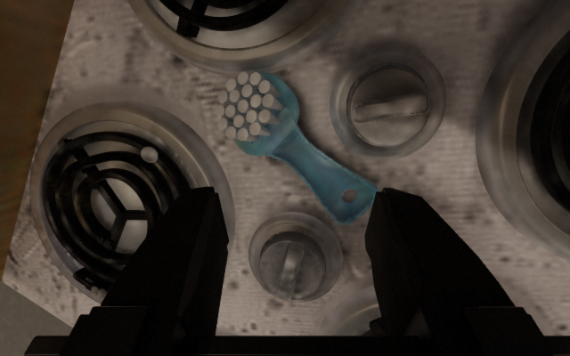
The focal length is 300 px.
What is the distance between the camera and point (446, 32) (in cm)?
13.6

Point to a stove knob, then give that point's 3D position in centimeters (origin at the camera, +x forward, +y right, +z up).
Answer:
[381,115], at (12.8, 4.1, 2.7)

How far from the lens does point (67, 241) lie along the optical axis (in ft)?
0.604

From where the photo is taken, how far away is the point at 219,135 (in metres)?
0.168

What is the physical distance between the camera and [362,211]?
0.153 metres

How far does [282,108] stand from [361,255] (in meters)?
0.090

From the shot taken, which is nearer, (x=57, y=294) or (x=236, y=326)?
(x=236, y=326)

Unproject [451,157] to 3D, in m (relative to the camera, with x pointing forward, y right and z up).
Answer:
(0.146, 0.081, 0.010)

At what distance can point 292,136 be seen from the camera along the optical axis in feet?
0.476

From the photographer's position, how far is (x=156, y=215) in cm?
16.9

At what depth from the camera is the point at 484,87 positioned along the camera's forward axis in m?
0.138

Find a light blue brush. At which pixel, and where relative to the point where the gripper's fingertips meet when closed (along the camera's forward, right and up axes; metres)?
(254,122), offset (0.043, -0.017, 0.034)

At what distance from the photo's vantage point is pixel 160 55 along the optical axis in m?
0.166

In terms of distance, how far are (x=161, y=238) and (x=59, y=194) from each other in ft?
0.498

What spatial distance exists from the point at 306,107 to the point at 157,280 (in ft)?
0.387

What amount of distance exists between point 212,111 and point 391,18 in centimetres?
10.0

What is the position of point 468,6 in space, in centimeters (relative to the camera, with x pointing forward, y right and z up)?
(13.3, 8.0, 7.5)

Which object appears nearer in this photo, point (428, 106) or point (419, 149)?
point (428, 106)

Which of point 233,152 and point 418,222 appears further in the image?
point 233,152
